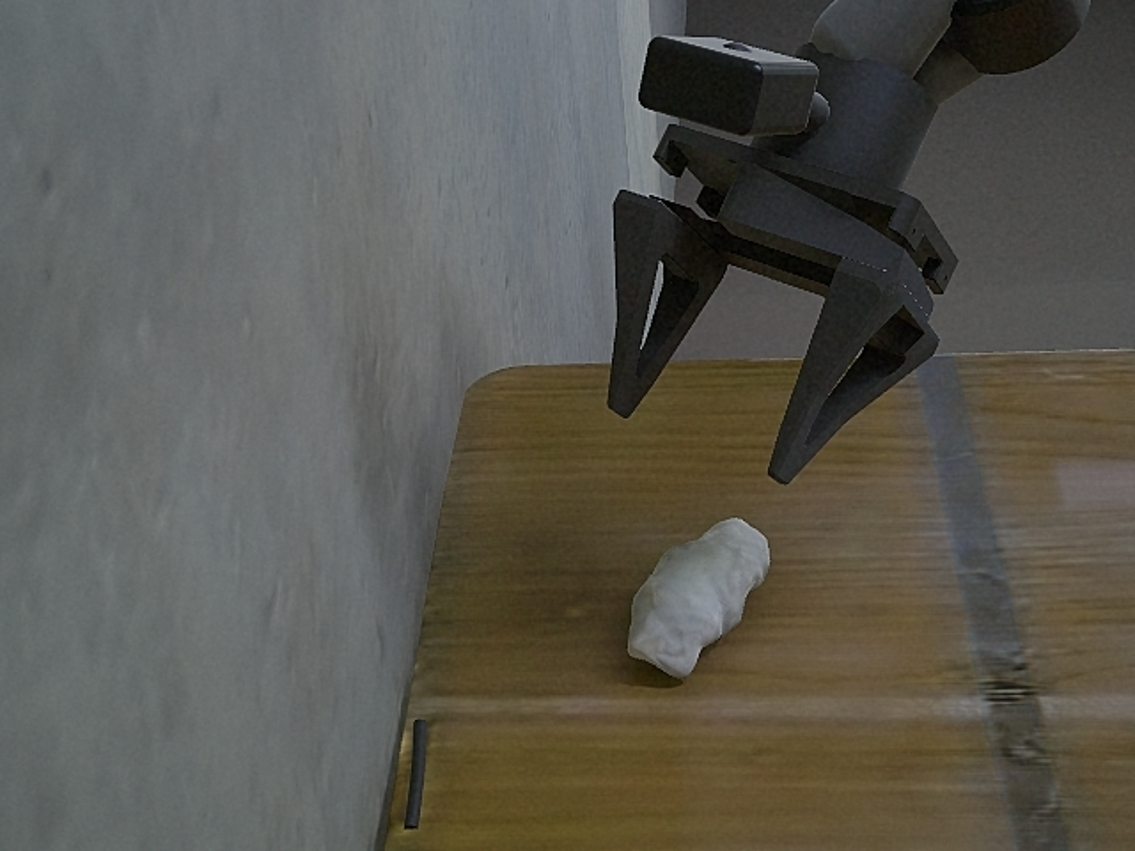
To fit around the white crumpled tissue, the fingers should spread 38 mm.
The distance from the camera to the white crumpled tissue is 604 mm.
